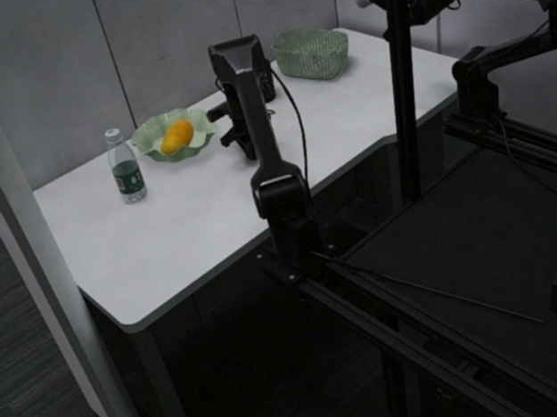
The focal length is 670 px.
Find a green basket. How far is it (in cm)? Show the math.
Position in the image: (295, 67)
Edge pixels: (272, 51), (347, 57)
Span in the image = sqrt((347 - 272)^2 + (57 - 51)^2) = 75 px
Real span ≈ 21.8 cm
Depth = focal length * real span / span in the image = 670 * 21.8 / 75 = 194.7 cm
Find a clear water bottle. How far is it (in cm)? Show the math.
Position in the image: (126, 172)
Edge pixels: (113, 173), (138, 164)
Span in the image = sqrt((138 - 113)^2 + (173 - 164)^2) = 27 px
Real span ≈ 5.8 cm
Depth = focal length * real span / span in the image = 670 * 5.8 / 27 = 143.9 cm
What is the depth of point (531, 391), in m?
1.036
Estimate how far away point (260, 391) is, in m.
1.993
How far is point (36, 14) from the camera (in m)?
1.526
